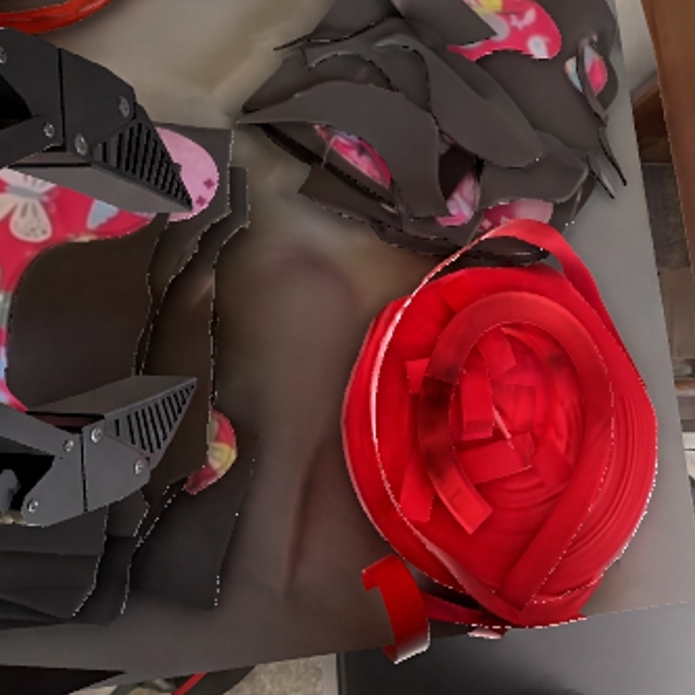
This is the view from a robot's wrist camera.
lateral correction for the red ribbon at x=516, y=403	right
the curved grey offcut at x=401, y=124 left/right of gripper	right
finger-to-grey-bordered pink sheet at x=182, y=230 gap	6.7 cm
